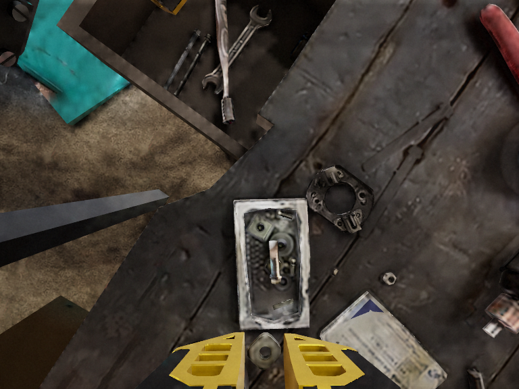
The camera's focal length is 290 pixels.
measured depth of the dark brush holder ring at 354,218:
190 mm
left-right and up-down from the tool axis to the steel open end spanner at 257,22:
4 mm to the left / 228 mm up
L/R of the red handled pliers at 492,13 w.r.t. gripper:
right
in-hand camera vertical offset from the gripper axis to the red handled pliers at 492,13:
181 mm up
